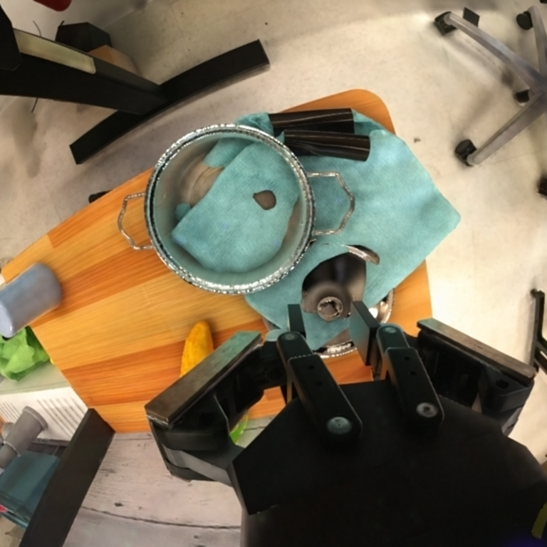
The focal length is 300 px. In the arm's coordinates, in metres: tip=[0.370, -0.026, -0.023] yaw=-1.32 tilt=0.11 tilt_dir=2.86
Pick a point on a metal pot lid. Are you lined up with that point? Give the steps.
Metal pot lid: at (339, 278)
Spot straight below the gripper: (319, 289)
Offset right in the image ~ 0.015 m
Offset up in the image ~ 0.009 m
Image right, in the arm's axes = (cos(yaw), sin(yaw)) = (cos(-1.32), sin(-1.32)) = (0.248, -0.969)
Image up, in the arm's axes = (-sin(yaw), cos(yaw)) = (0.969, 0.248)
Move = offset right * image right + offset up * image up = 0.015 * (0.248, -0.969) + 0.009 * (0.969, 0.248) = (0.012, -0.012) m
New position = tip + move = (0.370, -0.026) + (0.012, -0.012) = (0.382, -0.038) m
Length of the move = sqrt(0.012**2 + (-0.012)**2) = 0.017 m
Lined up (within 0.02 m)? 0.017 < 0.02, so yes
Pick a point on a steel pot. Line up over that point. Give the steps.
Steel pot: at (191, 184)
Spot straight below the gripper: (319, 289)
Offset right in the image ~ -0.082 m
Offset up in the image ~ 0.076 m
Image right, in the arm's axes = (cos(yaw), sin(yaw)) = (cos(-1.32), sin(-1.32)) = (0.248, -0.969)
Image up, in the arm's axes = (-sin(yaw), cos(yaw)) = (0.969, 0.248)
Move = offset right * image right + offset up * image up = -0.082 * (0.248, -0.969) + 0.076 * (0.969, 0.248) = (0.053, 0.098) m
New position = tip + move = (0.370, -0.026) + (0.053, 0.098) = (0.423, 0.072) m
Length of the move = sqrt(0.053**2 + 0.098**2) = 0.111 m
Lined up before moving (within 0.02 m)? 0.111 >= 0.02, so no
